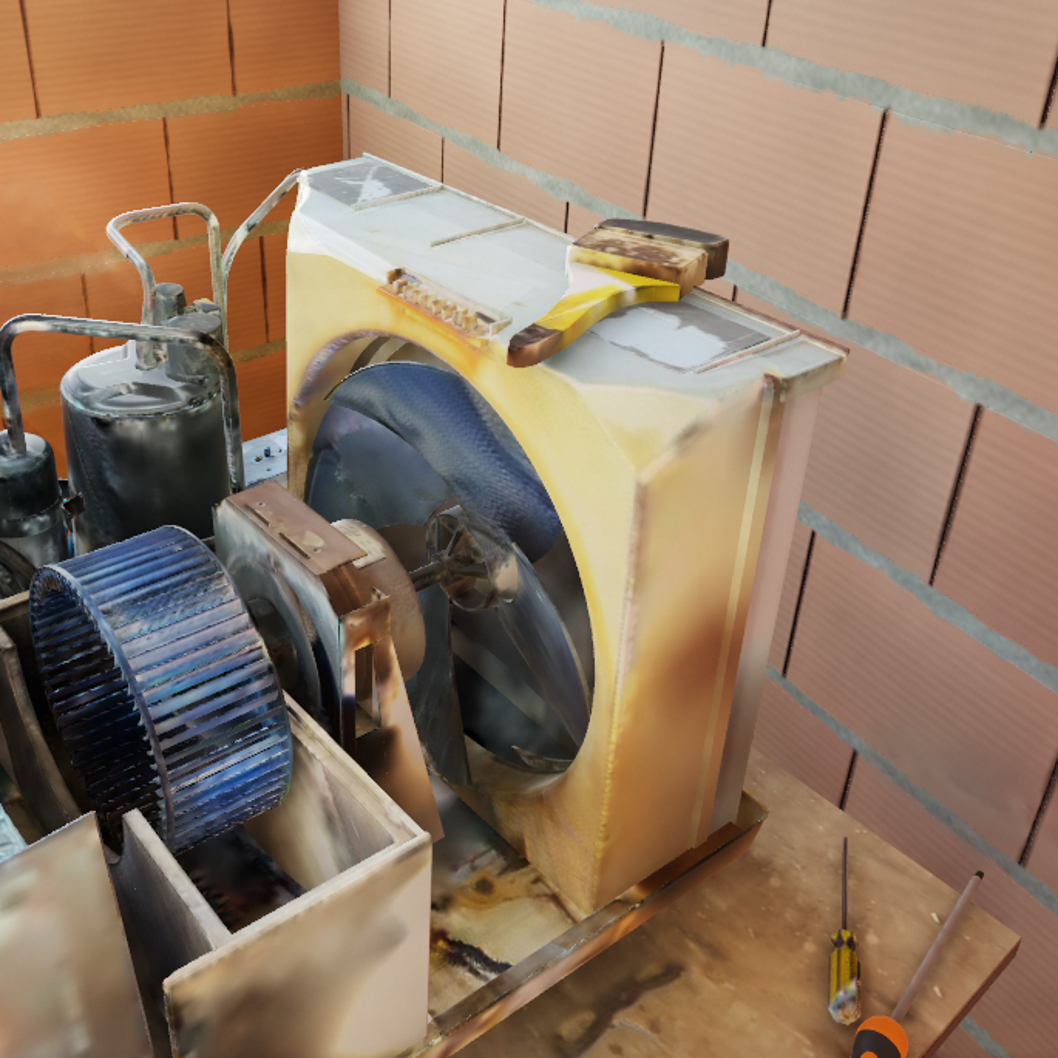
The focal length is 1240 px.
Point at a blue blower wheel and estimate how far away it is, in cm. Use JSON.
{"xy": [175, 629], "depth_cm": 62.9}
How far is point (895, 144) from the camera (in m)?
1.042
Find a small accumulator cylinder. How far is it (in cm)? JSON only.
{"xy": [39, 530], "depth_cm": 79.6}
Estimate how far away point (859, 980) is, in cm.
71.0
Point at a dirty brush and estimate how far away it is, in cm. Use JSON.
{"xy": [607, 284], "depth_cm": 67.6}
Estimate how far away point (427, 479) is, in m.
0.823
